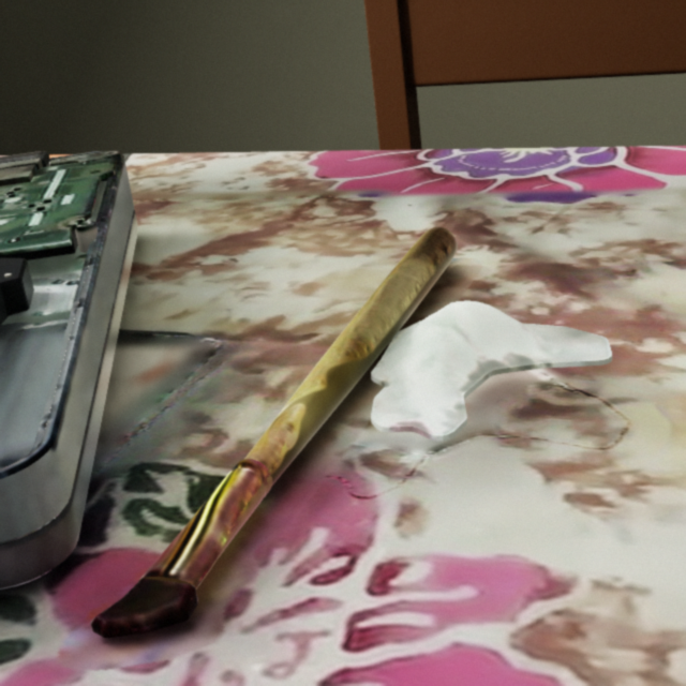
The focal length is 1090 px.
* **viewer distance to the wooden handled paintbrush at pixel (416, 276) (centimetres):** 27.5
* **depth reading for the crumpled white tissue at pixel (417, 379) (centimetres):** 23.4
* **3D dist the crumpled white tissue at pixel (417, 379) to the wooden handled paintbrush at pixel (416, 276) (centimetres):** 4.8
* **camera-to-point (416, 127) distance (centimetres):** 103.2
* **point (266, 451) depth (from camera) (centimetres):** 20.2
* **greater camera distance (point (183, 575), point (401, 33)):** point (401, 33)
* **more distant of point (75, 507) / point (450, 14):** point (450, 14)
